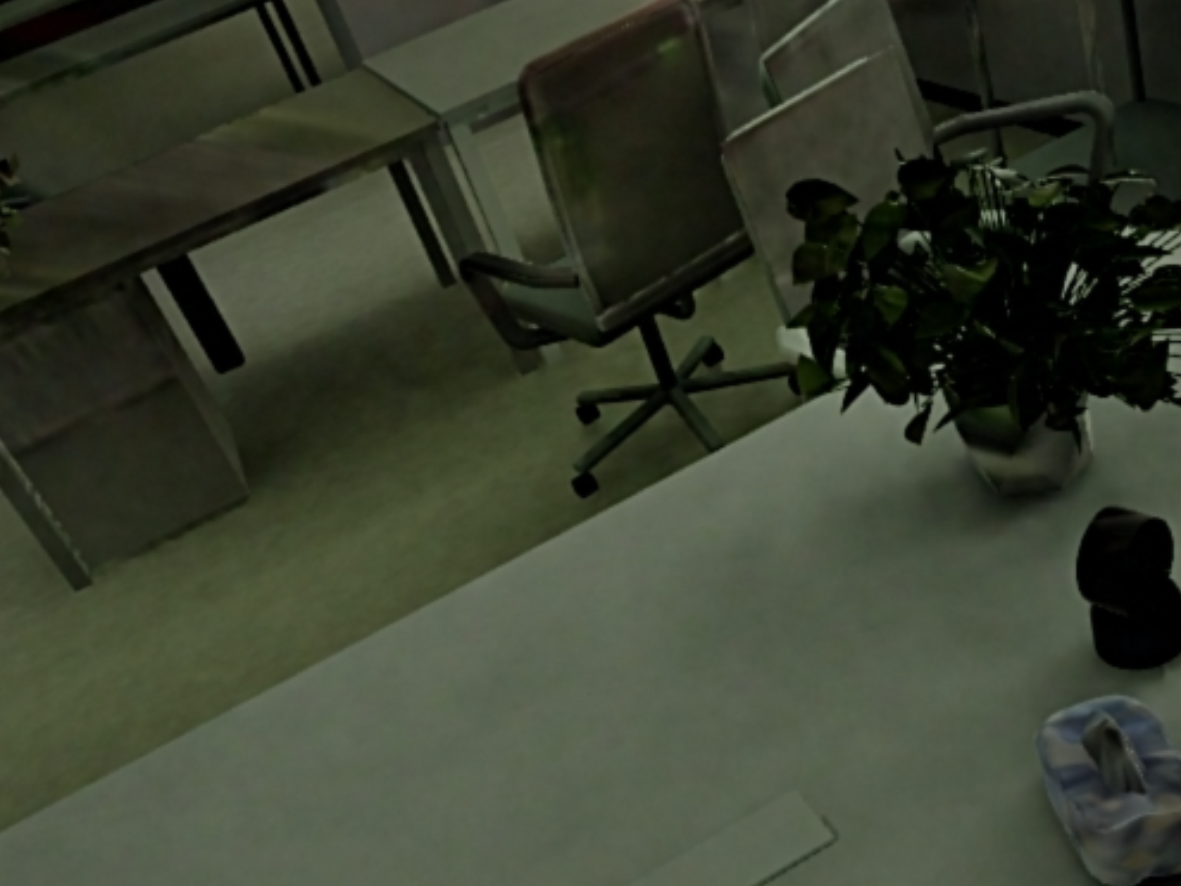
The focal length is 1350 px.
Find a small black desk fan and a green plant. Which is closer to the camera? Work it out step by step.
Small black desk fan: pixel (1127, 584), depth ~ 113.1 cm
Green plant: pixel (1025, 425), depth ~ 132.6 cm
Compare the depths: 113.1 < 132.6
Answer: small black desk fan
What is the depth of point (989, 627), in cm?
129.0
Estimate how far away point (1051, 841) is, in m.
1.067
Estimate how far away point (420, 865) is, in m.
1.257
